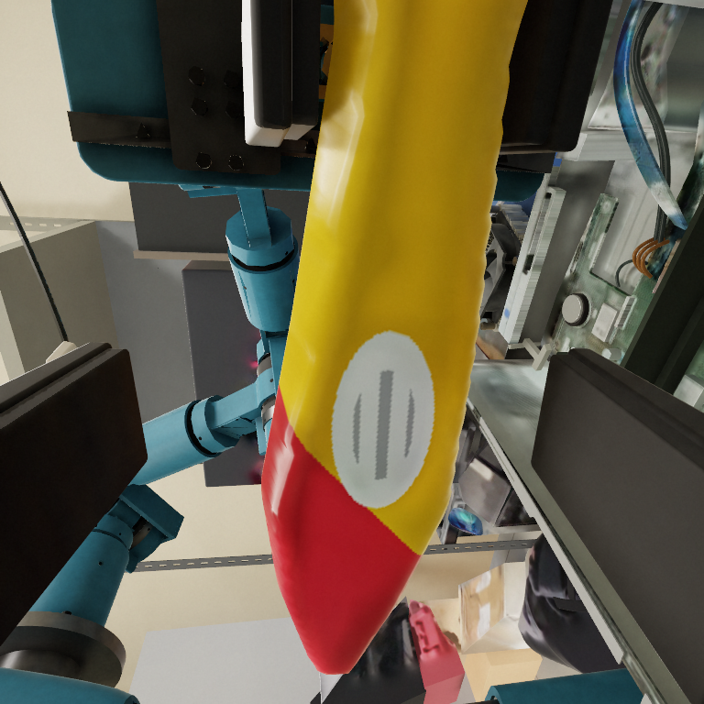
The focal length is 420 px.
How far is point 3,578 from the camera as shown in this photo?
46mm

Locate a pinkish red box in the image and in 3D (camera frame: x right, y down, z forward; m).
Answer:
(437, 676), at (0.330, 1.249, 1.607)

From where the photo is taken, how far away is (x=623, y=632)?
0.160 m

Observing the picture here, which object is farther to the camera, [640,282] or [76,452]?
[640,282]

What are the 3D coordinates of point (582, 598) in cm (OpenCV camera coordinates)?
(9.5, 10.1, 17.2)

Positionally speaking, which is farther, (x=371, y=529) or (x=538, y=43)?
(x=371, y=529)

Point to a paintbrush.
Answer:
[385, 368]

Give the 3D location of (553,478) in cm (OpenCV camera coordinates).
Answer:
(3.3, 2.1, 6.9)

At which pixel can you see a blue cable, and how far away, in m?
(627,30), 0.192 m

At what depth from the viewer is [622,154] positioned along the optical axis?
0.830 feet

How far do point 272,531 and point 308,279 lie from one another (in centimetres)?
4.6

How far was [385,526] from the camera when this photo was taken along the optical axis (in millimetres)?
75

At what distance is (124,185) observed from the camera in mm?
1225

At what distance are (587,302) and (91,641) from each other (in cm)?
58.5

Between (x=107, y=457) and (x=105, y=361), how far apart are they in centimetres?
1.5

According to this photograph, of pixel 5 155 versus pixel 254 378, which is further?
pixel 5 155

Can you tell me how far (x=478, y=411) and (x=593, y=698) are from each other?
0.371 meters

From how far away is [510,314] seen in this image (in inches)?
12.54

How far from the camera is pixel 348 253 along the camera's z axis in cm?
5.3

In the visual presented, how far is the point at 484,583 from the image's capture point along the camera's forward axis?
1.542 m
